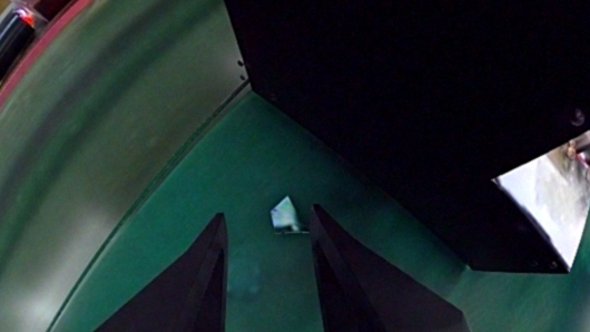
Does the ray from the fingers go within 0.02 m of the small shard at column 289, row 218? nope
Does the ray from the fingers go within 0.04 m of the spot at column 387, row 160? nope
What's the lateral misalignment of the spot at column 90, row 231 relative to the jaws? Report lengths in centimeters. left: 13.3
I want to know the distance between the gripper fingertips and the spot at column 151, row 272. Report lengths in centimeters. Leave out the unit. 9.9
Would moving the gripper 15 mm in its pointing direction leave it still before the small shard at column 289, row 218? yep
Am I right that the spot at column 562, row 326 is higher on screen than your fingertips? nope
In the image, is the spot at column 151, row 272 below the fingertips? yep
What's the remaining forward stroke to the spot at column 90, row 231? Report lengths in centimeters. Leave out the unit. 4.1
